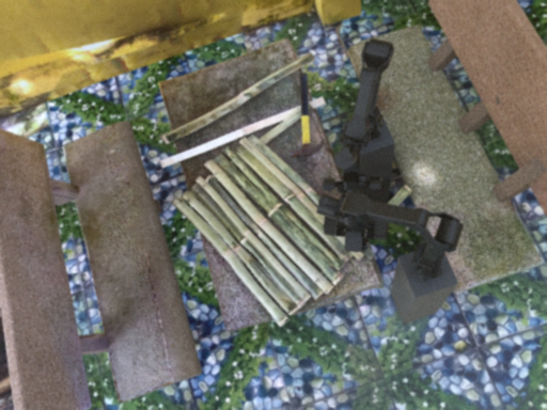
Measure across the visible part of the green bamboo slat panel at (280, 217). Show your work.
Physical size ≈ 62.4 cm
Edges: (228, 146), (332, 288)
Size in pixels = √((332 - 228)² + (288 - 146)²) = 176 px
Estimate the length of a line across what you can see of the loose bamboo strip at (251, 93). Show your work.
Physical size ≈ 64.1 cm
Edges: (164, 142), (314, 58)
Size in pixels = √((314 - 164)² + (142 - 58)²) = 172 px
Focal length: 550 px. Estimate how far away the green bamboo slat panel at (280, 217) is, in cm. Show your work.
Distance from the camera = focal length × physical size / size in pixels = 550 × 62.4 / 176 = 195.0 cm
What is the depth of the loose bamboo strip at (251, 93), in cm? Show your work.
Distance from the camera = focal length × physical size / size in pixels = 550 × 64.1 / 172 = 205.0 cm
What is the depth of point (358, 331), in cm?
226.3
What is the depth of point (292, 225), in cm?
181.1
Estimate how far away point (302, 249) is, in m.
1.780
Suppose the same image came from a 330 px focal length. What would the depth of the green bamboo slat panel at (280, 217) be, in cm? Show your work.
Distance from the camera = focal length × physical size / size in pixels = 330 × 62.4 / 176 = 117.0 cm
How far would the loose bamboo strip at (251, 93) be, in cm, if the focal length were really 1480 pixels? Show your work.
Distance from the camera = focal length × physical size / size in pixels = 1480 × 64.1 / 172 = 551.6 cm
